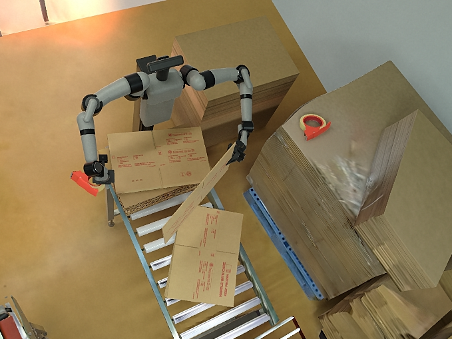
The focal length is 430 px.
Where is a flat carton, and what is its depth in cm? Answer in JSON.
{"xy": [136, 172], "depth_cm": 229.6}
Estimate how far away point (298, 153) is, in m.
2.530
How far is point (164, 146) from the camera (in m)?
2.400
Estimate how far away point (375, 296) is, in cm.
252.5
